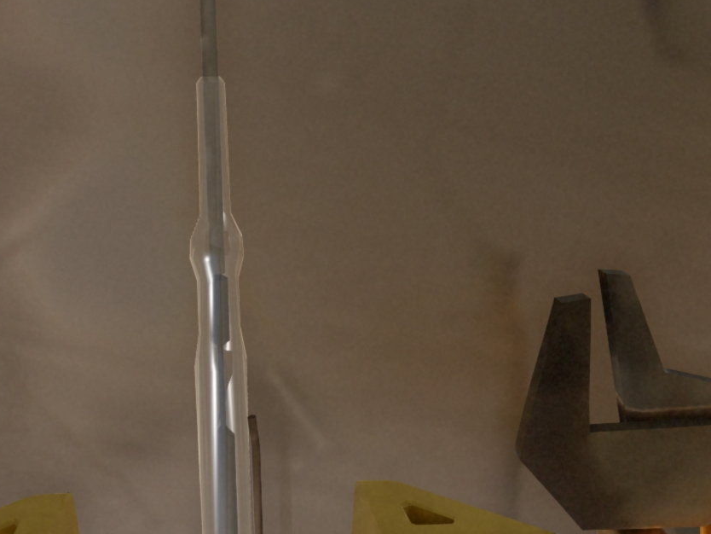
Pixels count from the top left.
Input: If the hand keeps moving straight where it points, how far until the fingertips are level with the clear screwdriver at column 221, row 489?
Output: 2.8 centimetres from the fingertips.
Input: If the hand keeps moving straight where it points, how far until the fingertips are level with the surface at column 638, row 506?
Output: 2.4 centimetres from the fingertips.
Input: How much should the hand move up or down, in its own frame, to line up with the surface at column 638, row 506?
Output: The up/down move of the end effector in its own frame that lines it up with the surface at column 638, row 506 is 3.0 centimetres down.
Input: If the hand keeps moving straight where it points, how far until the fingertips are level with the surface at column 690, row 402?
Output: 3.3 centimetres from the fingertips.
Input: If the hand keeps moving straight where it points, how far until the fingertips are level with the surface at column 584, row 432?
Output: 2.9 centimetres from the fingertips.
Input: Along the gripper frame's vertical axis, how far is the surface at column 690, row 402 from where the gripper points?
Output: The gripper's vertical error to the surface at column 690, row 402, expressed in its own frame, is 1.4 centimetres down.
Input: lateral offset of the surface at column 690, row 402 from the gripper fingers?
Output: It comes to 8.5 centimetres right.
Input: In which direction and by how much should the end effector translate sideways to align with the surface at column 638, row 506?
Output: Probably 7.5 centimetres right.
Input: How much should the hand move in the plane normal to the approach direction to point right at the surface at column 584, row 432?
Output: It's 6.4 centimetres right and 1.6 centimetres down in the gripper's frame.
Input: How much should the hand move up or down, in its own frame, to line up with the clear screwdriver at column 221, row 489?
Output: The gripper should go 2.4 centimetres down.
